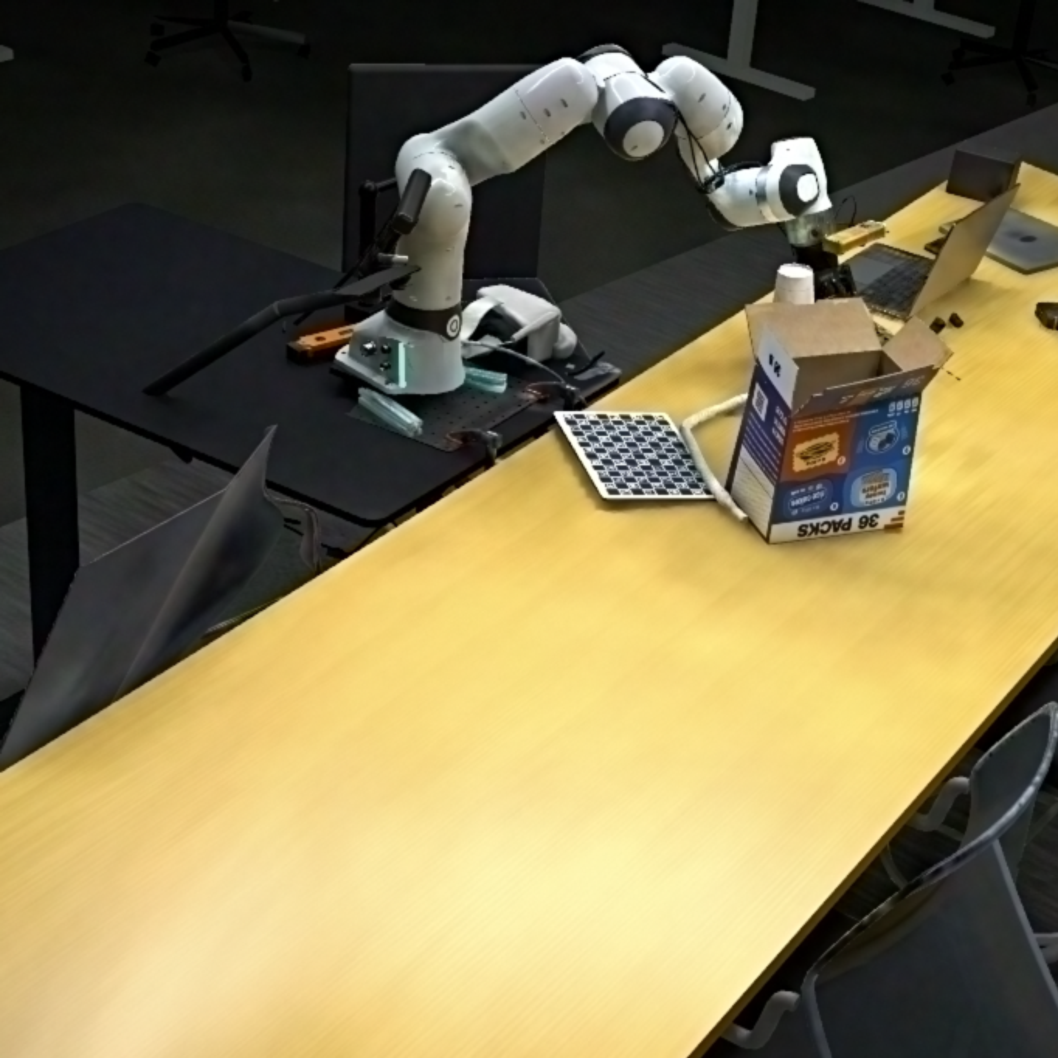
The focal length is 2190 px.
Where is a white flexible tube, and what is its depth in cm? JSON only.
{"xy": [684, 427], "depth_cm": 359.1}
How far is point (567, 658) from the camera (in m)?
3.000
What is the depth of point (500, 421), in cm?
361.3
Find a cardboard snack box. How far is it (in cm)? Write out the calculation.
Location: (857, 402)
Endpoints: (826, 536), (852, 298)
Size in the image = √((852 − 826)² + (536 − 298)²) = 239 px
Real size ≈ 38.7 cm
Depth = focal length × real size ÷ size in the image = 2190 × 38.7 ÷ 239 = 354.6 cm
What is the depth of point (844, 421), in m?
3.245
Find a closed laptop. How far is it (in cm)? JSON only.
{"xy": [1038, 253], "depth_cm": 443.9}
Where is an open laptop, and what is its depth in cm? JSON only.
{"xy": [891, 278], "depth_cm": 425.8}
